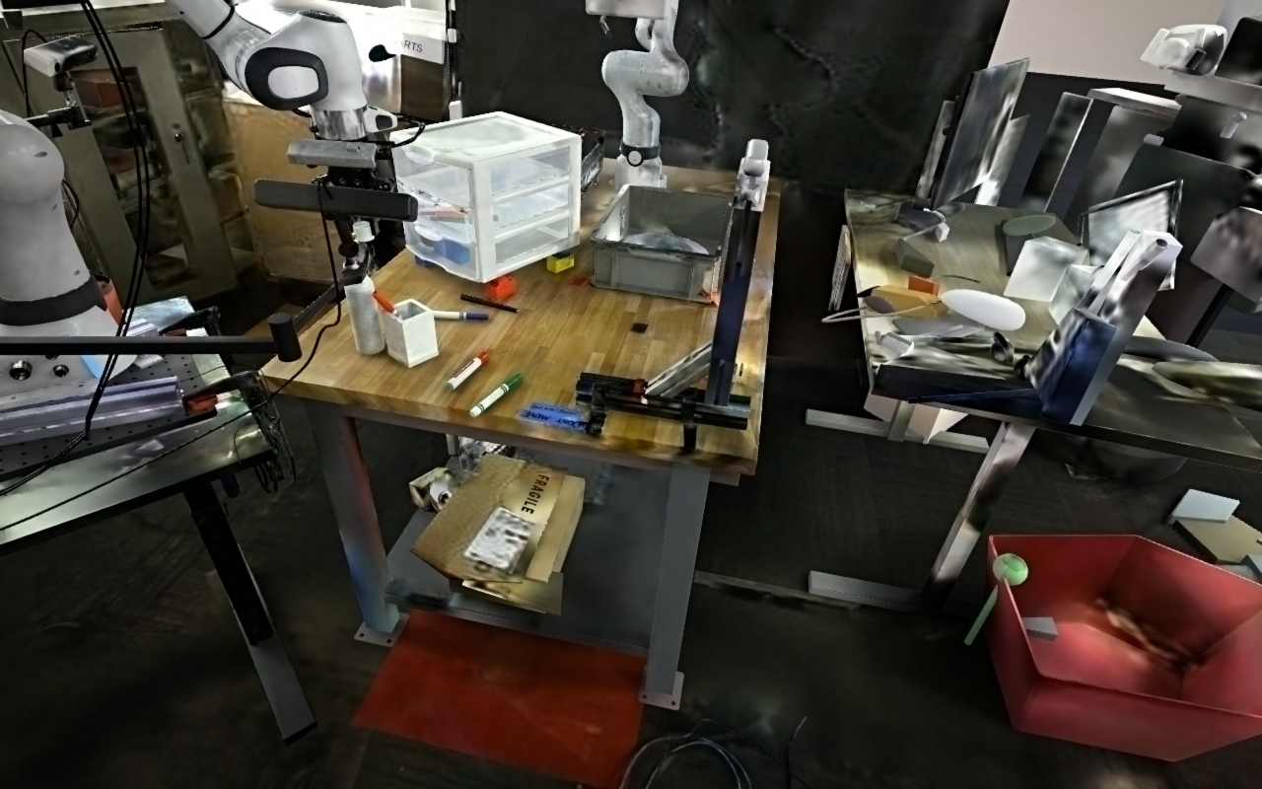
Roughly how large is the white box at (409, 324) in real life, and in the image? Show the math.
Actual size ≈ 12.1 cm
Edge pixels: (405, 300), (416, 364)
Apparent size = sqrt((416 - 405)^2 + (364 - 300)^2) = 65 px
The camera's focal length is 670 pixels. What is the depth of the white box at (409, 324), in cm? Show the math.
Distance = focal length * actual size / apparent size = 670 * 12.1 / 65 = 124.7 cm
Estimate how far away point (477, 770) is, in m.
1.40
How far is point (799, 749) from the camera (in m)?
1.47
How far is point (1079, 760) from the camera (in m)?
1.49
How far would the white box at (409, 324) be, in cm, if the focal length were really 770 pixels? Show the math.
Distance = focal length * actual size / apparent size = 770 * 12.1 / 65 = 143.3 cm
